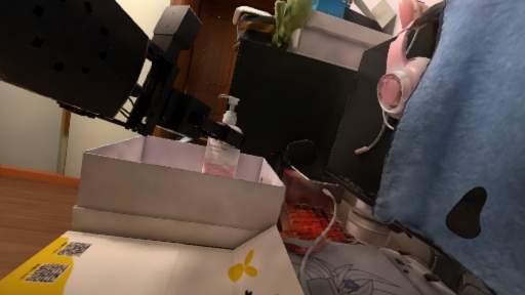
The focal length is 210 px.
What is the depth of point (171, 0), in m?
1.620
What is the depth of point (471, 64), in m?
0.248
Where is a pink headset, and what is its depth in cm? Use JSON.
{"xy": [389, 98], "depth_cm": 33.5}
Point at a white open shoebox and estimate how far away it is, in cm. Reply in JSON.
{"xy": [188, 194], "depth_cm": 29.3}
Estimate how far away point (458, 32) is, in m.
0.254
